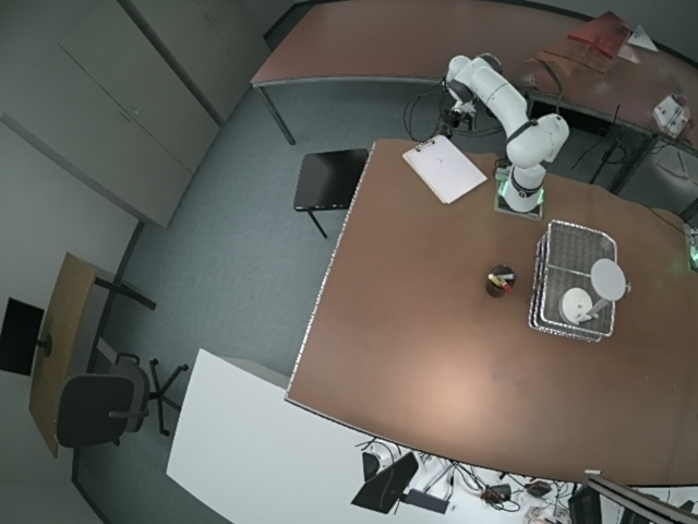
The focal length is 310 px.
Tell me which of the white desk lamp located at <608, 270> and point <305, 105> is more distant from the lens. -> point <305, 105>
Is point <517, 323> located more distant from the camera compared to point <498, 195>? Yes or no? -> No
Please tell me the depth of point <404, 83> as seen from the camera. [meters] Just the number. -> 2.490
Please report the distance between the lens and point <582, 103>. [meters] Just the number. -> 1.155
